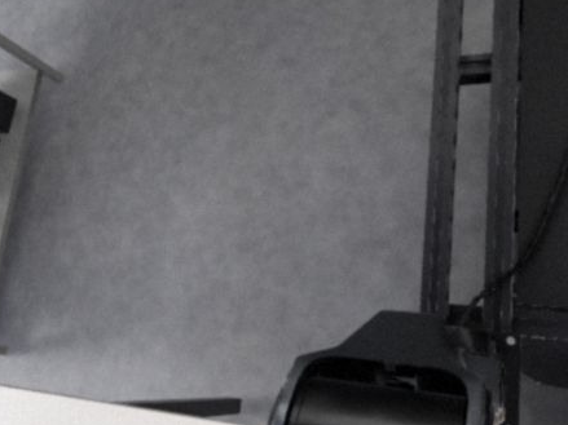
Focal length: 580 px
From where the picture was taken, the point at <18, 268> is about 2.01m away.
In the depth comparison of the point at <457, 299> and the point at <44, 309>, the closer one is the point at <457, 299>.
Along the camera's viewing axis, the point at <157, 53> is 2.03m out.
As the crow flies, the point at <18, 268> to the point at <66, 194> is 0.31m.
In this image, the depth of the point at <66, 194> is roughly 2.01m.
The point at <334, 288> is at a depth of 1.55m.
By my estimate, the point at <21, 344> is 1.92m from the camera.
